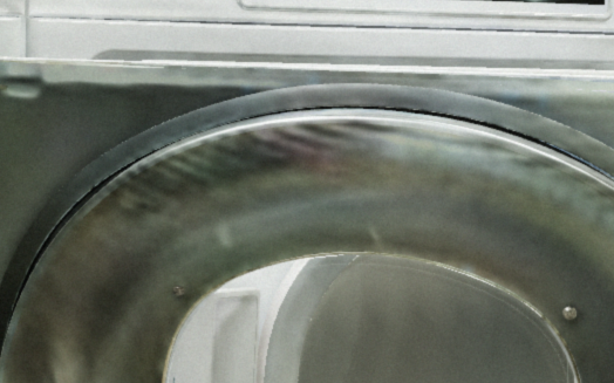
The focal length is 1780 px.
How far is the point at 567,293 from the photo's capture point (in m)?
1.17

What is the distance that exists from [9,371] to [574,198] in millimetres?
401

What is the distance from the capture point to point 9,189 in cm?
123.2

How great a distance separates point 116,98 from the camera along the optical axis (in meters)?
1.21

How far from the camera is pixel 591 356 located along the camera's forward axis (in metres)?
1.17

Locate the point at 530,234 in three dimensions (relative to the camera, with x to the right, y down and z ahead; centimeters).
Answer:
(14.6, 2.8, 117.0)

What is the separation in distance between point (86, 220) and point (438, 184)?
0.24m

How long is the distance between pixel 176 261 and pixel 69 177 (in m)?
0.09

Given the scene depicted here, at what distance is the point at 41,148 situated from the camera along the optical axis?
1.23 metres

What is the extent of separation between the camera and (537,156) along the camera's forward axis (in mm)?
1137

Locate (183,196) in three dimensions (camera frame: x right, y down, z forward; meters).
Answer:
(-0.084, 0.003, 1.205)

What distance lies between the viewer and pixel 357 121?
115.7cm

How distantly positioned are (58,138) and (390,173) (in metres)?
0.23

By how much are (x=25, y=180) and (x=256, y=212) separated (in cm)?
16.4

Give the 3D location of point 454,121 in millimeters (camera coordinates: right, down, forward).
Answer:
(95, -45, 1155)

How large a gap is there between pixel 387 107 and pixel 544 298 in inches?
6.37

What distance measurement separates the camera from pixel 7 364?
3.996 feet

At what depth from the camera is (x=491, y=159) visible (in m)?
1.15
